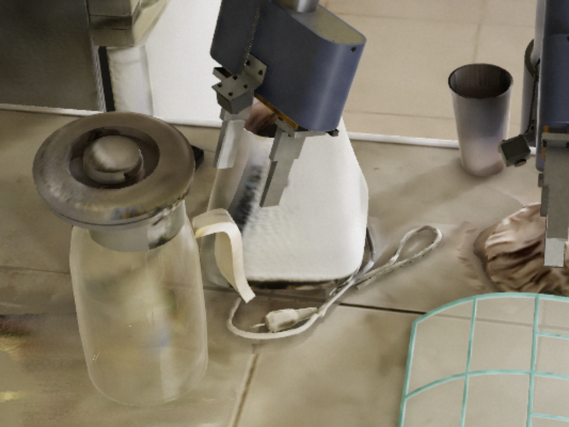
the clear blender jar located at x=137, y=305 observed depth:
1.52 metres.
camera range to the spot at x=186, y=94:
2.17 metres.
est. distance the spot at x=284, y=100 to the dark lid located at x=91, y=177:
0.18 metres.
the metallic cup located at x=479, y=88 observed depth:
1.82 metres.
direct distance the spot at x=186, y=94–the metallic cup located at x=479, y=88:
0.48 metres.
